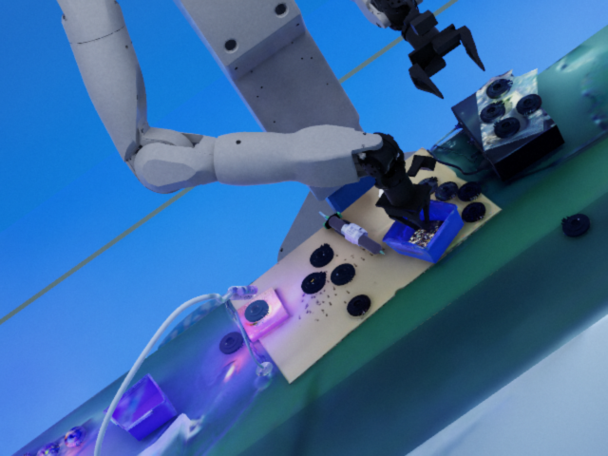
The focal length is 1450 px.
Prompt: Does the surface at (355,71) lie farther from the camera than the green conveyor belt located at (519,295)? (Y/N)
Response: Y.

Prompt: How far away does the black box located at (537,147) sit from the point where this was shot? Measure in feet.
Response: It's about 9.6 feet away.

Prompt: Find the depth of the silvery foil located at (531,80). Measure in feet.
Response: The camera is 9.9 feet from the silvery foil located at (531,80).

Prompt: Is the cardboard sheet located at (317,314) less than 4 feet away from where the picture was taken? (Y/N)
Response: N.

Prompt: Camera-to-surface at (429,85) range? Measure in feet.
Response: It's roughly 8.8 feet from the lens.

Prompt: How far into the scene is the surface at (425,67), counting from the camera? Measure in feet.
Response: It's about 9.0 feet away.

